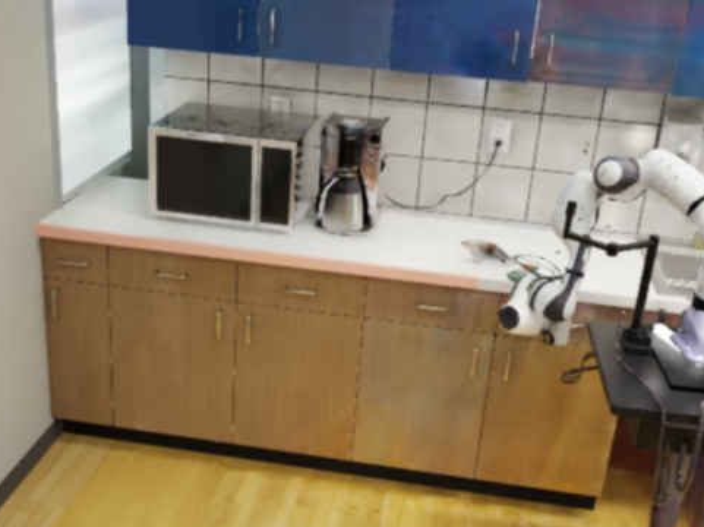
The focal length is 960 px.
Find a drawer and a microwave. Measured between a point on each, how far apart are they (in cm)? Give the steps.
Drawer: at (199, 284), depth ≈ 320.9 cm
Microwave: at (234, 177), depth ≈ 319.1 cm
Difference across the image ≈ 37.4 cm
Depth difference = 320.9 − 319.1 = 1.8 cm
Straight-line distance = √(difference across the image² + depth difference²) = √(37.4² + 1.8²) = 37.4 cm
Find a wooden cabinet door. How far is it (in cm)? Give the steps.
Pixel: (423, 419)
Opposite edges: (357, 388), (484, 406)
Apparent size = √((484 − 357)² + (406 − 388)²) = 128 px
True size ≈ 43.0 cm
Distance = focal length × true size / apparent size = 960 × 43.0 / 128 = 322.5 cm
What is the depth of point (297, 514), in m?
3.260
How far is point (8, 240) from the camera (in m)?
3.018
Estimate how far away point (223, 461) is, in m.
3.525
